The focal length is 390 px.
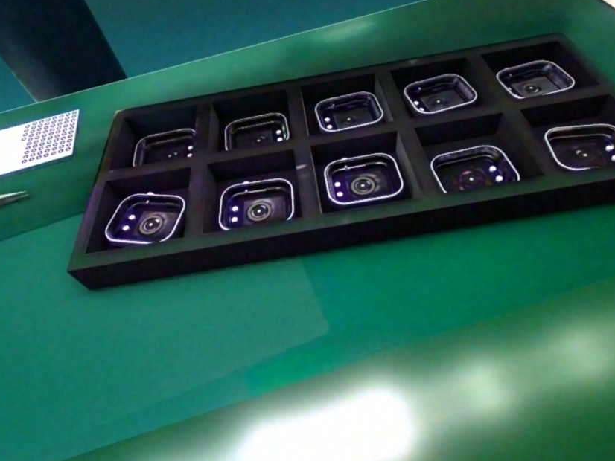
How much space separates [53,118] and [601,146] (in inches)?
19.38

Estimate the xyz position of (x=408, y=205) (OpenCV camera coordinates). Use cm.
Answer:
(6.4, -1.6, 25.0)

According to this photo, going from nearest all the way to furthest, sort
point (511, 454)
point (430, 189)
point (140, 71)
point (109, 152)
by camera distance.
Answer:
point (511, 454), point (430, 189), point (109, 152), point (140, 71)

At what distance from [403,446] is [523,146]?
0.207 meters

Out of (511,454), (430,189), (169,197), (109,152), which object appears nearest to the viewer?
(511,454)

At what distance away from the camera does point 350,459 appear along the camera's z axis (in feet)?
0.639

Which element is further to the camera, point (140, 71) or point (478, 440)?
point (140, 71)

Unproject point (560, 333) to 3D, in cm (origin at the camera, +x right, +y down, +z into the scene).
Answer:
(14.0, 5.7, 21.6)

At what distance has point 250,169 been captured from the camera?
12.13 inches

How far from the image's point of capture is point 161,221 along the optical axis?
292mm

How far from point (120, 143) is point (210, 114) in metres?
0.079

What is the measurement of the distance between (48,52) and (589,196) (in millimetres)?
710

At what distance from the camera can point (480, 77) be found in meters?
0.317

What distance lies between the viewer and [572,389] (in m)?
0.199

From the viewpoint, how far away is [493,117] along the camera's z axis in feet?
0.958

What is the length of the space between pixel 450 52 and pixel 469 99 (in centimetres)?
5.2

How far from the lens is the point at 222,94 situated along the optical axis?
35.2cm

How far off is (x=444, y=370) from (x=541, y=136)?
0.199 meters

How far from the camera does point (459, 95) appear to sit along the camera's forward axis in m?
0.334

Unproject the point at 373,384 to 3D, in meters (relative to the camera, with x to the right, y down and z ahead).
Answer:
(0.036, 0.084, 0.214)

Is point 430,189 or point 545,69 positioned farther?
point 545,69

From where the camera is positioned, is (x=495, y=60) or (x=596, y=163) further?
(x=495, y=60)

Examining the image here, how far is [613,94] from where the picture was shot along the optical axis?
284 mm
